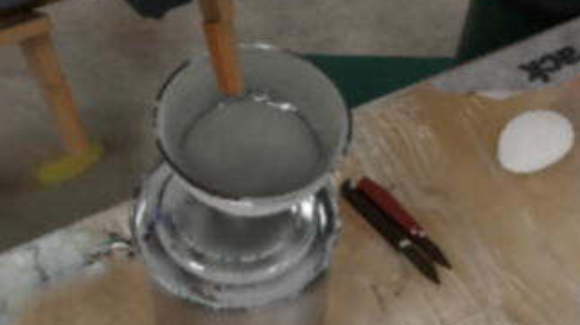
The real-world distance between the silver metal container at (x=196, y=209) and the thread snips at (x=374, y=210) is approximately nineteen centimetres.
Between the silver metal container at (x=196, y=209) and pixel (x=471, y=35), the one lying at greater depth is pixel (x=471, y=35).
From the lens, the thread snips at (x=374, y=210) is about eighty-three centimetres away.
